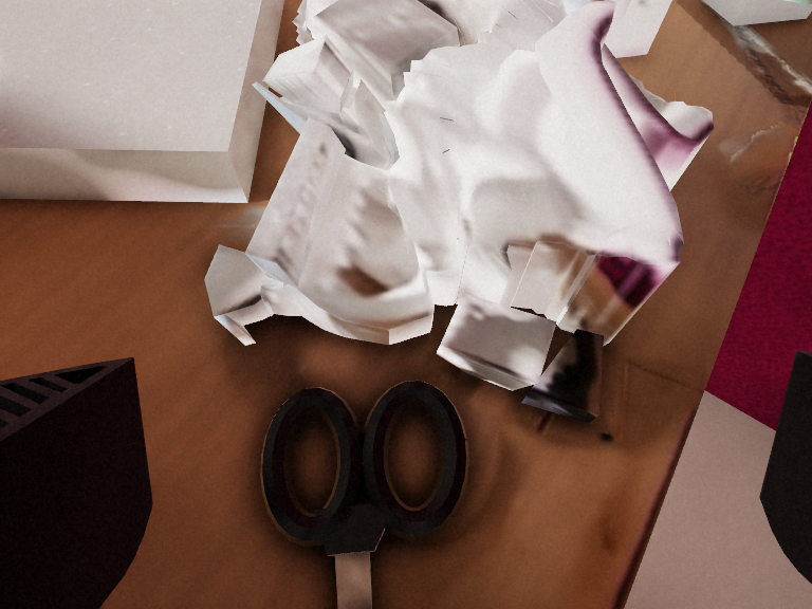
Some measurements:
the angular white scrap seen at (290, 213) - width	19 millimeters
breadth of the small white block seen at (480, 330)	34 millimeters
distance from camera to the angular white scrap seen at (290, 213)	165 millimeters
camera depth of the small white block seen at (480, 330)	161 millimeters
